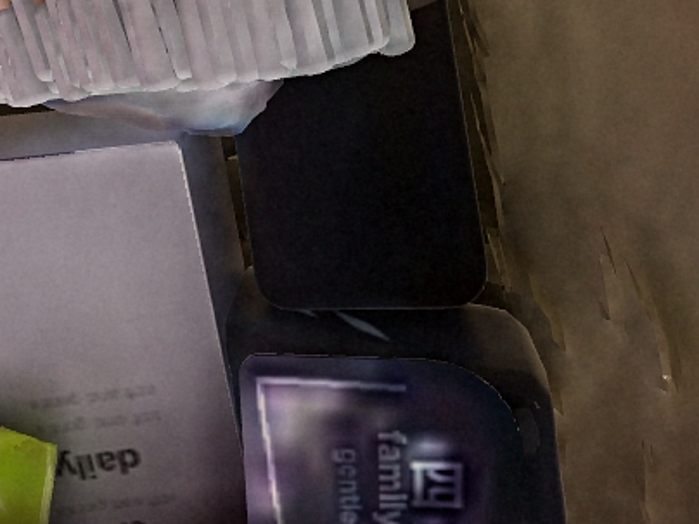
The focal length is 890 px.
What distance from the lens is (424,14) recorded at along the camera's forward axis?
0.129m

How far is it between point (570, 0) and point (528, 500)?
77 mm

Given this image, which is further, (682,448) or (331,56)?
(682,448)

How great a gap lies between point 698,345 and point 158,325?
0.083 meters

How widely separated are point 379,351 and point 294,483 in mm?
23

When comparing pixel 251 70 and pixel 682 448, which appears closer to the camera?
pixel 251 70

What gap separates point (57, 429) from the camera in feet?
0.473

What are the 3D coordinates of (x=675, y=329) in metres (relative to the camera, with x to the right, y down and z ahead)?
(0.051, 0.010, 0.137)

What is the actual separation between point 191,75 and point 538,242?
7.4 centimetres

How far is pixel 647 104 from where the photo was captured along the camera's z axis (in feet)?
0.415

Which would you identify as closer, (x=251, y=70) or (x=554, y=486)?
(x=251, y=70)

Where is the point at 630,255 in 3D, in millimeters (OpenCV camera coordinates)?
(44, -1, 138)

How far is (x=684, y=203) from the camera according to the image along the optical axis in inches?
4.91

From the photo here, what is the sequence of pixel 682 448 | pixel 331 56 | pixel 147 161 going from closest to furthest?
pixel 331 56
pixel 147 161
pixel 682 448

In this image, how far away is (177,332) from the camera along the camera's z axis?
0.138m

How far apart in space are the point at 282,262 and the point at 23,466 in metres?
0.051

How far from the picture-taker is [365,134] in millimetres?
135

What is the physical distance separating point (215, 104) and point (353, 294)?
39mm

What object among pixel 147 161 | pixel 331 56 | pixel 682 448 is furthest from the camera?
pixel 682 448

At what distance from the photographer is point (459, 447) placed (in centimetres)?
12.5

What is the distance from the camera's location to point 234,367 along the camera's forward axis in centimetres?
14.2

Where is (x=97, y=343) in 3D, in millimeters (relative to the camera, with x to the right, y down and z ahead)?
(-39, 13, 138)

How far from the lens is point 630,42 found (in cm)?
12.6
